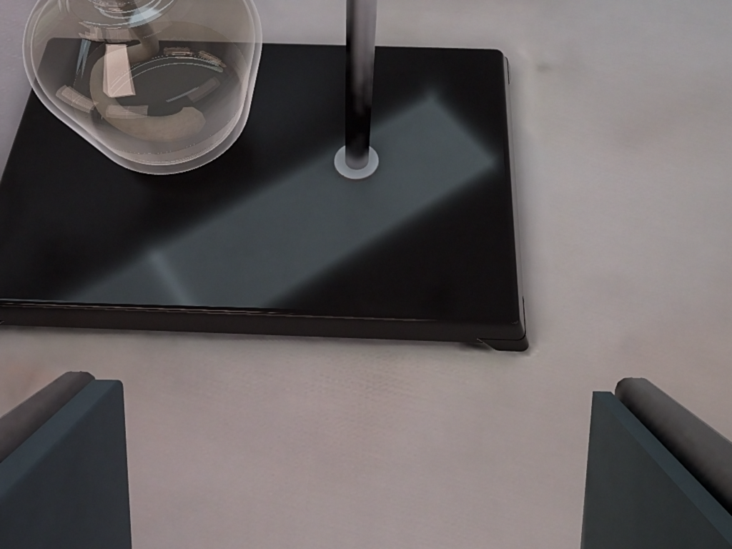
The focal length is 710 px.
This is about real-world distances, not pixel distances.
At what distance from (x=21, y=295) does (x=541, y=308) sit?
0.177m

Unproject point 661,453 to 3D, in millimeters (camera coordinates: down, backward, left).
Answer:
(16, -63, -26)

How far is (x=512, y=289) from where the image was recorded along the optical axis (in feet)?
0.779

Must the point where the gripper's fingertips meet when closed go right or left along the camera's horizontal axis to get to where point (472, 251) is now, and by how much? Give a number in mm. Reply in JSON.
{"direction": "right", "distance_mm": 38}

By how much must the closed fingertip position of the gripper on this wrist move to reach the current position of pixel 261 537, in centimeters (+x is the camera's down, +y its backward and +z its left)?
(5.7, -13.3, 3.0)

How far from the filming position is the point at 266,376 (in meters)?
0.237

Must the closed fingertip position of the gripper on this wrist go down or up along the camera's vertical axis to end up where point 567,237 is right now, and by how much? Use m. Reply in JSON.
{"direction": "up", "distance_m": 0.036}

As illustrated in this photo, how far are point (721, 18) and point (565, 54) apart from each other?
0.244 feet

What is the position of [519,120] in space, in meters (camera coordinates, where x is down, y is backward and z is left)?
(-0.062, -0.287, -0.062)

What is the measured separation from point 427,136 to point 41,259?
0.144 meters

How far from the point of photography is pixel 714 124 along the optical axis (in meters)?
0.285

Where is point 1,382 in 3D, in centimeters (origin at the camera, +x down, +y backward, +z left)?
(3.6, -23.7, 12.1)

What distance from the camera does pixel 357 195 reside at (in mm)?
255

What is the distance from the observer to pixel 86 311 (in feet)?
0.776

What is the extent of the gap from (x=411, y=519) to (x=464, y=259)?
8.6 cm

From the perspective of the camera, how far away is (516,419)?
0.230m

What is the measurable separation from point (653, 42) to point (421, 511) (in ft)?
0.725

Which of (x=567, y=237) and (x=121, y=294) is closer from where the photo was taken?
(x=121, y=294)

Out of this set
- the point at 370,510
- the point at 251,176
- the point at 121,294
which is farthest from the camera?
the point at 251,176

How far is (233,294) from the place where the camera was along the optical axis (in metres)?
0.237

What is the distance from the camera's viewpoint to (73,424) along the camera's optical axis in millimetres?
66

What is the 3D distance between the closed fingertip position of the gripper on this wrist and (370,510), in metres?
0.145

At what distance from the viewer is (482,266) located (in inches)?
9.51

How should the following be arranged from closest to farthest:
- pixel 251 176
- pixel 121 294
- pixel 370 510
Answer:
pixel 370 510 → pixel 121 294 → pixel 251 176

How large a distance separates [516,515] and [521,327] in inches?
2.33

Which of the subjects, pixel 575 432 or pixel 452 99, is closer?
pixel 575 432

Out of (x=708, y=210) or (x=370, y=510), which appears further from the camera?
(x=708, y=210)
